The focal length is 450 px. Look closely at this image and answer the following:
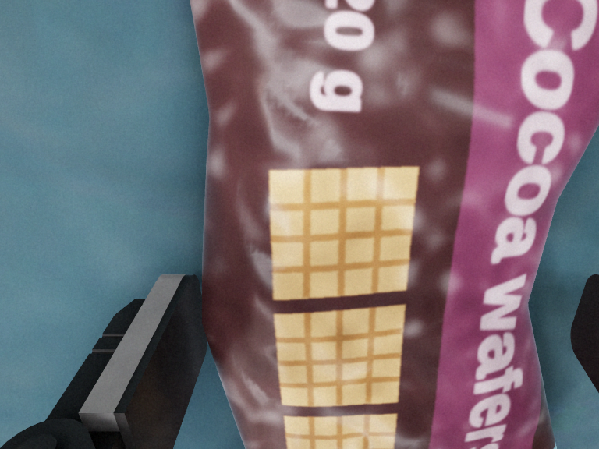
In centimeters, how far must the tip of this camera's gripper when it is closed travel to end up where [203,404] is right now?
6.7

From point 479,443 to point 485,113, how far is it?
3.13 inches

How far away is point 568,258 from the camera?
12.8cm

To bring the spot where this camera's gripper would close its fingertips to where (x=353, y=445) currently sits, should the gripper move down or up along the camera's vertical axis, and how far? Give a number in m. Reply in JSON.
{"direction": "down", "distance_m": 0.033}

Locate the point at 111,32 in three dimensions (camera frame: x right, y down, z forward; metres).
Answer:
(-0.034, -0.035, 0.086)

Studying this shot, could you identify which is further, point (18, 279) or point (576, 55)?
point (18, 279)

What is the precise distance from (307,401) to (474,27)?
7.6 cm

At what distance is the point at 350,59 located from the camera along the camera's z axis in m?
0.07

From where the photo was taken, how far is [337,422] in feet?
0.31

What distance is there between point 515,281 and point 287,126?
0.06 meters

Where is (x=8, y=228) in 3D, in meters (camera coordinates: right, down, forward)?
(-0.061, 0.001, 0.101)

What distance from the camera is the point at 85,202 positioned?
0.10 meters

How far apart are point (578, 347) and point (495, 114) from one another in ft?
0.20

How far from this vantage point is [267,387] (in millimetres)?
93

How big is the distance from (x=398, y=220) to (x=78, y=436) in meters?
0.06

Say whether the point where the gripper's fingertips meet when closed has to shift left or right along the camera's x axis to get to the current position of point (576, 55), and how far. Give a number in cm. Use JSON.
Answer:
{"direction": "right", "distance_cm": 2.6}

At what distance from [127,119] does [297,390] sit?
6.4 cm

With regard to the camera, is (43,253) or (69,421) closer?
(69,421)

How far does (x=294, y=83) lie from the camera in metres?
0.07

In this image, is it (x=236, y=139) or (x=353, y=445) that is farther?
(x=353, y=445)

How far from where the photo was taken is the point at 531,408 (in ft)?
0.36

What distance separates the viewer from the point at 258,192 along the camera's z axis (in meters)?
0.07

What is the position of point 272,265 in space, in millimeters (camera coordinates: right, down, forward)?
(-4, 7, 77)

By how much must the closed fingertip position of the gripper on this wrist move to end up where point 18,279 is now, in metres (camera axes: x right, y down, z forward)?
(-0.084, -0.003, 0.000)

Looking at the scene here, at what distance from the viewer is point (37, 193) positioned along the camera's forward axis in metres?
0.10
